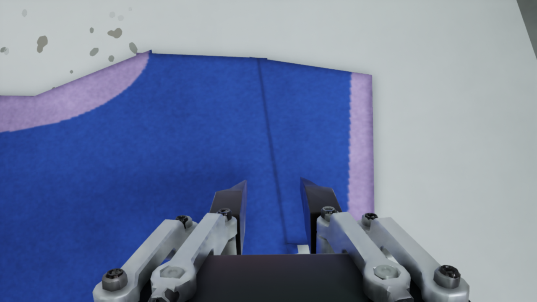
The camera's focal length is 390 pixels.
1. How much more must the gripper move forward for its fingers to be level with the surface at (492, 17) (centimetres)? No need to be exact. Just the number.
9
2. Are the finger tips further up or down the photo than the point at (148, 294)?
up
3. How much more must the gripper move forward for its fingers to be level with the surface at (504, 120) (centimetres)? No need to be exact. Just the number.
5
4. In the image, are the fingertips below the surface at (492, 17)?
yes
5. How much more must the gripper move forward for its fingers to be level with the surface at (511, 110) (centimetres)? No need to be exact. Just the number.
6
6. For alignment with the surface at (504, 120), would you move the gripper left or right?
right
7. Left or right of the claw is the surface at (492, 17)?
right
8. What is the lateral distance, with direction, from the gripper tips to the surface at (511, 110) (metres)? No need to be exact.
0.15 to the right
